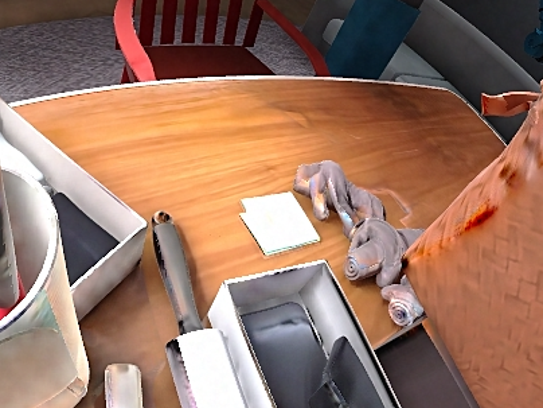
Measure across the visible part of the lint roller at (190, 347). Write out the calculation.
True size ≈ 4.3 cm
Endpoints: (166, 356), (224, 336)
Size in the image = √((224 − 166)² + (356 − 336)²) = 61 px
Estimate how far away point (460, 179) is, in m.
0.592
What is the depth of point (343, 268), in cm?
36.9
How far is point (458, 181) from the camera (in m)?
0.586
